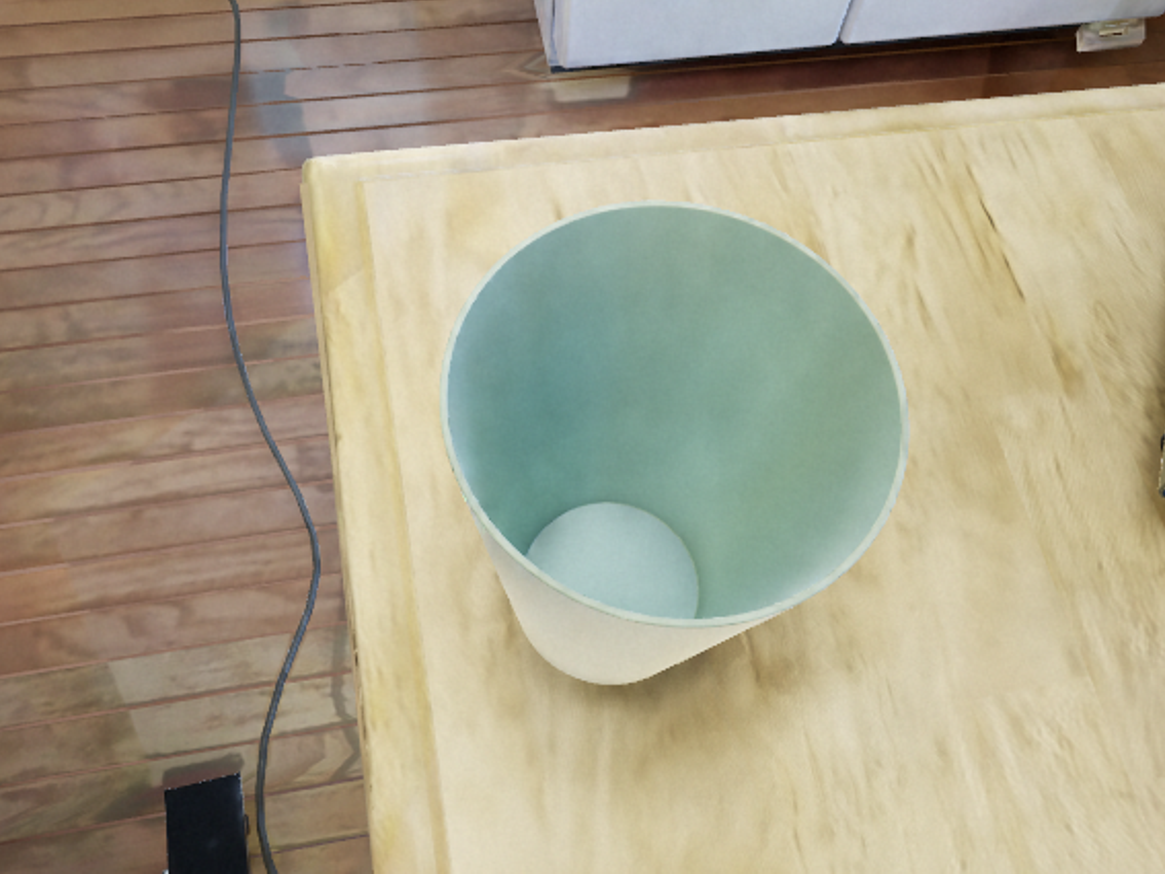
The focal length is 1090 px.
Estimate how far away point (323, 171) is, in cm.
37.7
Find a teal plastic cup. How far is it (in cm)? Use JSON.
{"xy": [625, 451], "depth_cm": 30.3}
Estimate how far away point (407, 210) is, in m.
0.370
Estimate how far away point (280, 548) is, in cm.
124.7
